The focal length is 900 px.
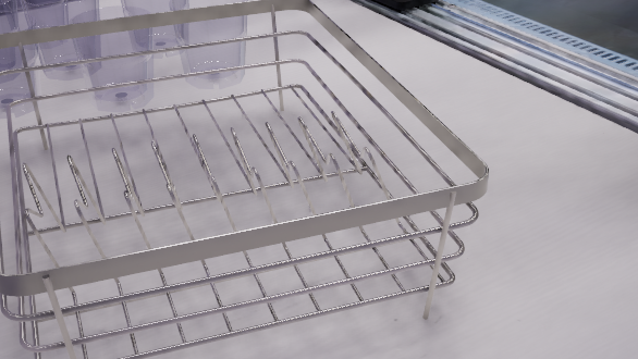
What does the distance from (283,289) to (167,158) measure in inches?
9.41

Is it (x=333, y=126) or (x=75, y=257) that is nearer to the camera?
(x=75, y=257)

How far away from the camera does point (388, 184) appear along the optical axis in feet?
2.579

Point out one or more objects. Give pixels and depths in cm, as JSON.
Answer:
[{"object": "wire dish rack", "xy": [8, 283], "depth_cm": 48.9}]

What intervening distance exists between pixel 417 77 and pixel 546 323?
0.433 m

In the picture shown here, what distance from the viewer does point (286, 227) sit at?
0.526 metres

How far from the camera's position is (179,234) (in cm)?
72.6

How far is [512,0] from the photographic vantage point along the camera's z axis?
123.8 centimetres

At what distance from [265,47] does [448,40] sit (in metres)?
0.223

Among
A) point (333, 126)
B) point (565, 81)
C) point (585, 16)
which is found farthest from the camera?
point (585, 16)

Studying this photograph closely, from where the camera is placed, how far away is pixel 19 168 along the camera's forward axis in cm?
77.4

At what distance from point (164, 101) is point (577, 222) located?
0.451 meters

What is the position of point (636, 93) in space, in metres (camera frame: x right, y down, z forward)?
(0.333, -0.091, 0.938)

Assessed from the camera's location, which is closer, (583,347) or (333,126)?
(583,347)

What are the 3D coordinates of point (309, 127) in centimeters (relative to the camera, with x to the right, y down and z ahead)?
(-0.9, -5.1, 88.8)

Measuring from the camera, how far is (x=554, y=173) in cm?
79.4

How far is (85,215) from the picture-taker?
755 mm

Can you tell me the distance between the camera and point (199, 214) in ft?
2.465
